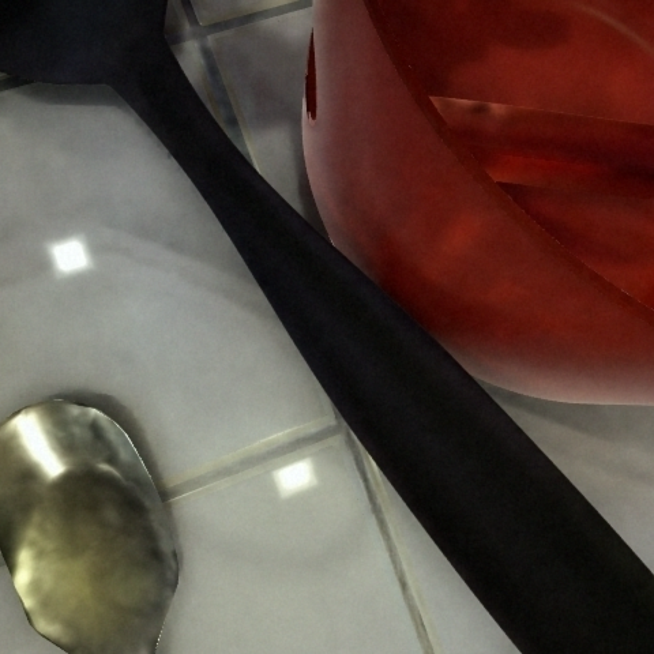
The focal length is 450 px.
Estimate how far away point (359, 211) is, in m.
0.071
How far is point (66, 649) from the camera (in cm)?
9.6
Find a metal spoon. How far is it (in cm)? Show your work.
Pixel: (117, 597)
Endpoints: (5, 563), (161, 501)
Span in the image = √((161 − 5)² + (563 − 501)²) = 168 px
Real span ≈ 3.5 cm
Depth = focal length × real span / span in the image = 450 × 3.5 / 168 = 9.4 cm
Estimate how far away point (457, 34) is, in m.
0.122
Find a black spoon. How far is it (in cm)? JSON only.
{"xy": [429, 417], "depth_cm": 7.7}
